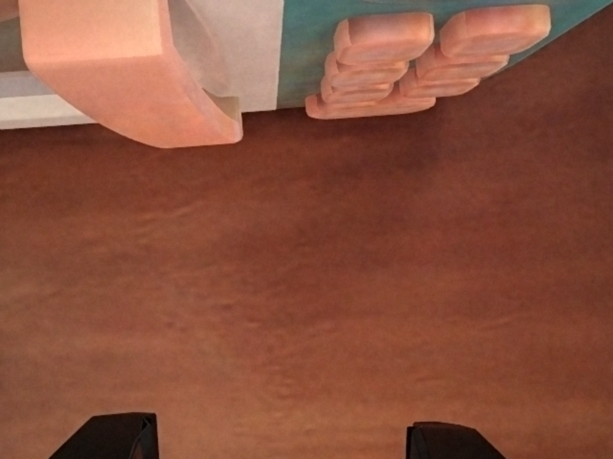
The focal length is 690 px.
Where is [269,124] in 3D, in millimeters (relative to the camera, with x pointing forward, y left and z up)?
(217, 12, 33)

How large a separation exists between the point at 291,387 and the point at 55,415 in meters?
0.074

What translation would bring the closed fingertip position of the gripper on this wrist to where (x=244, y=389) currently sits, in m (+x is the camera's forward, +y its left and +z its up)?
(0.082, 0.015, -0.011)

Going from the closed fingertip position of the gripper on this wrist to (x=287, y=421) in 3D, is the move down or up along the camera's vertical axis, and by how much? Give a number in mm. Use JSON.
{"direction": "down", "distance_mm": 21}

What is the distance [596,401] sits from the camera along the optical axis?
223mm

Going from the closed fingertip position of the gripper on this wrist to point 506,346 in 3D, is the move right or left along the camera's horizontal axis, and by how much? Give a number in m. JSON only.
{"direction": "right", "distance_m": 0.069}

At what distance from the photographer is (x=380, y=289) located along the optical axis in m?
0.219

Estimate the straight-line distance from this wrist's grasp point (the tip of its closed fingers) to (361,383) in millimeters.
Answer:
87

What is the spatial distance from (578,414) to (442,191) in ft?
0.279

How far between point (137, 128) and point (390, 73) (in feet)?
0.176

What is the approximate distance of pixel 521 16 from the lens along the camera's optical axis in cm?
12.0

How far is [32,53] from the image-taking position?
0.298ft

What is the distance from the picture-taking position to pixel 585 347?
223 millimetres

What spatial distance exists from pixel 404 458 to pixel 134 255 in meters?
0.108

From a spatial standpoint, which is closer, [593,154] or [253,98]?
[253,98]

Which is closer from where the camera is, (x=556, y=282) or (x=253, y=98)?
(x=253, y=98)

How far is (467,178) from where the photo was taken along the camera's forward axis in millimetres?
221

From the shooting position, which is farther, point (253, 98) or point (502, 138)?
point (502, 138)

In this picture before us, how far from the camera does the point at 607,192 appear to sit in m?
0.223

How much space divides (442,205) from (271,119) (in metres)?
0.061

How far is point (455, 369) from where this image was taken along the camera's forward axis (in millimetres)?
221

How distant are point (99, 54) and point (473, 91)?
0.504ft

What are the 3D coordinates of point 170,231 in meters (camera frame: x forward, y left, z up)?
(0.216, 0.043, -0.001)

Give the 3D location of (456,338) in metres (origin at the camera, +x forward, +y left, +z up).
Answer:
(0.221, -0.048, -0.035)

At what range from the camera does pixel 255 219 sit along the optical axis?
0.713 ft
